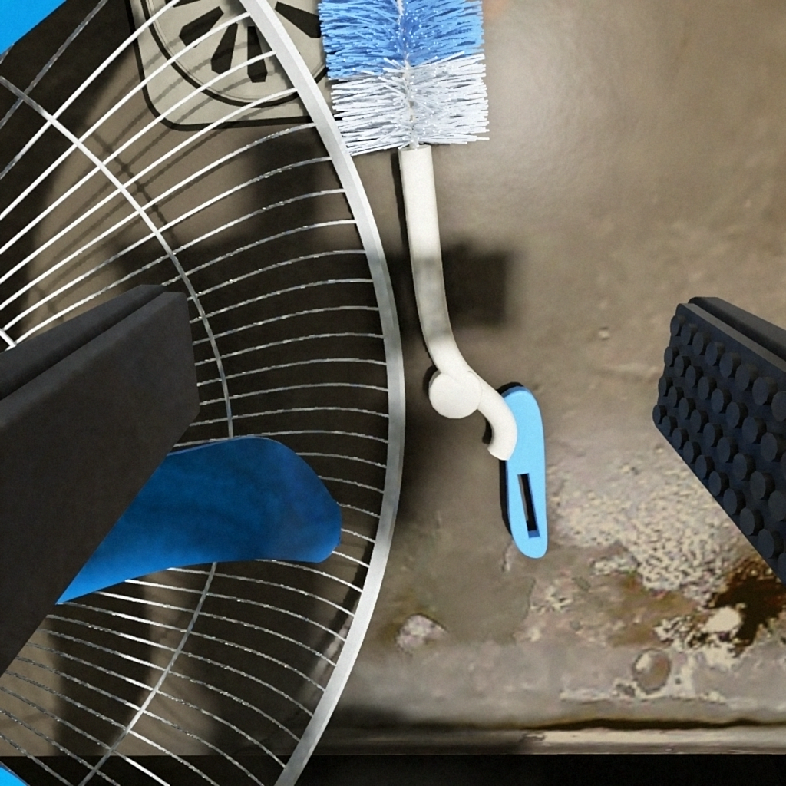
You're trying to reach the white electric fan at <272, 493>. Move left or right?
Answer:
left
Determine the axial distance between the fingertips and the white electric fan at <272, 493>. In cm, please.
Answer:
about 8.1 centimetres
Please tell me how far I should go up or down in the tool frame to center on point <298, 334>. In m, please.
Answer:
down 0.047 metres
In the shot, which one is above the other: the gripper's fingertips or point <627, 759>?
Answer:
the gripper's fingertips
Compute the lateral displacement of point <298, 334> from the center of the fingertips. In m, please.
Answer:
left 0.050 metres
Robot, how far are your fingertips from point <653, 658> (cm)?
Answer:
about 29.5 centimetres
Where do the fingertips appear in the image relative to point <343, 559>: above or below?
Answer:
above
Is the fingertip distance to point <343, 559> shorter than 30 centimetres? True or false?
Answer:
true
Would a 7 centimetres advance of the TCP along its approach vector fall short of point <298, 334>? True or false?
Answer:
true
